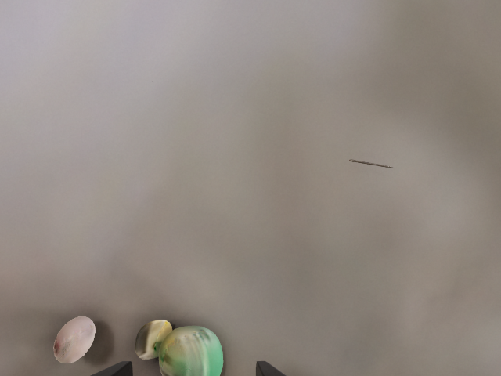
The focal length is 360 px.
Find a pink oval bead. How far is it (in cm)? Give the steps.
Position in the image: (77, 338)
Opposite edges: (61, 327), (86, 352)
Apparent size = √((86 − 61)² + (352 − 327)²) = 35 px
True size ≈ 1.3 cm
Distance = focal length × true size ÷ apparent size = 360 × 1.3 ÷ 35 = 13.4 cm
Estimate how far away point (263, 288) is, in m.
0.144
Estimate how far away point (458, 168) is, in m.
0.133
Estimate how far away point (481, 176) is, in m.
0.133
